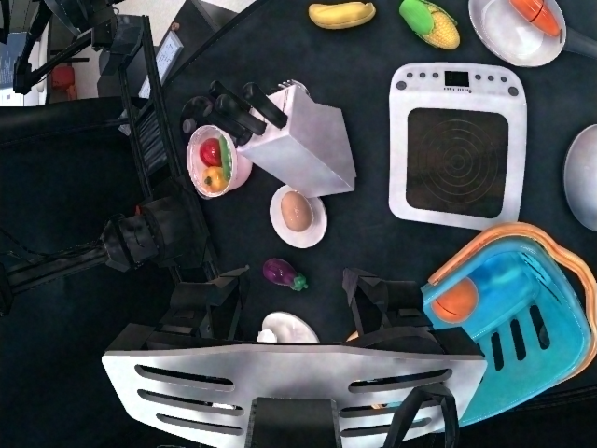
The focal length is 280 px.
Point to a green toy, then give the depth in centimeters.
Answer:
(420, 24), 21.8 centimeters

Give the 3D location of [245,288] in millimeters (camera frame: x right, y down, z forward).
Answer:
(-35, 44, 181)

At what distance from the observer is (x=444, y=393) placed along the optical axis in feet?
0.233

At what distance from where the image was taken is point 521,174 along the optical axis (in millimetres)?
217

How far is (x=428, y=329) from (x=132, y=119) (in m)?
0.791

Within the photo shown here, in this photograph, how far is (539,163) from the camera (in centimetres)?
22.5

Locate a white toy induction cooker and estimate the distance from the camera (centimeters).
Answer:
(475,175), 24.7 centimeters

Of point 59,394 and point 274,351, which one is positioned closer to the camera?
point 274,351

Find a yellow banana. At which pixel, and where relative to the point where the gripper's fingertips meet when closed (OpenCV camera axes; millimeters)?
(334,19), offset (45, -288, 76)

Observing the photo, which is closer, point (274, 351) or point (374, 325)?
point (274, 351)

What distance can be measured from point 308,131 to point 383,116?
0.377ft

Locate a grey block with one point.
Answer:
(304, 166)

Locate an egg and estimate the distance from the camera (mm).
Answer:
(297,206), 373 mm

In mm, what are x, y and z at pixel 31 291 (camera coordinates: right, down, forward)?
(-639, 162, 428)

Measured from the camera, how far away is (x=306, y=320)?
1.575 ft

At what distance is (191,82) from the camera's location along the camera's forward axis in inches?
18.52

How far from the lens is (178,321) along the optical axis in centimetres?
10.8

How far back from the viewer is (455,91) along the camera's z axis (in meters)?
0.233

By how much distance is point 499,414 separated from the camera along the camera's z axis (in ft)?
0.989

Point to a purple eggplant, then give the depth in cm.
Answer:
(289, 277), 43.2 cm

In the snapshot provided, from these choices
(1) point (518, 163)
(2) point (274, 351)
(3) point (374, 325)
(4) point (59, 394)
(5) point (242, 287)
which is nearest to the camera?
(2) point (274, 351)

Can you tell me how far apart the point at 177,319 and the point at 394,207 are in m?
0.264

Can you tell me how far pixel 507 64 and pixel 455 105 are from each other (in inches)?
3.75
